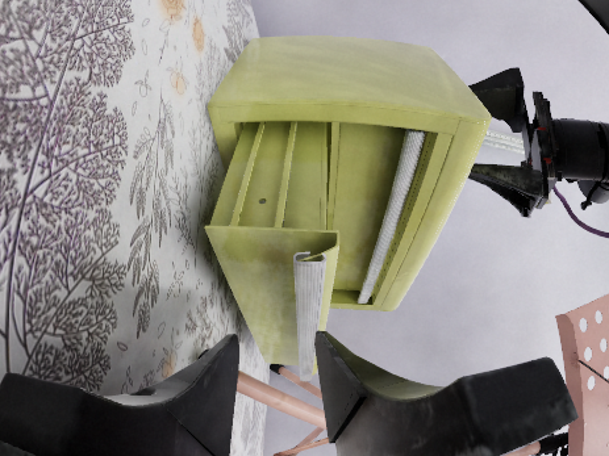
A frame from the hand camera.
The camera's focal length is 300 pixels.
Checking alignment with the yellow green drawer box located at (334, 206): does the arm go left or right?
right
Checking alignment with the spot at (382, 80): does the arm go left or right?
right
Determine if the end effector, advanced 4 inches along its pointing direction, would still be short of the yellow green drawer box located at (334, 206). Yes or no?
yes
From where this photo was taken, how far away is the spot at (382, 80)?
around 6.5 inches
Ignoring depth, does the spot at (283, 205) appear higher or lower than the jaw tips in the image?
higher
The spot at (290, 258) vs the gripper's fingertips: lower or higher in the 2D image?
higher
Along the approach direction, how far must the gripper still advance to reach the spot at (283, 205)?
around 1.5 inches
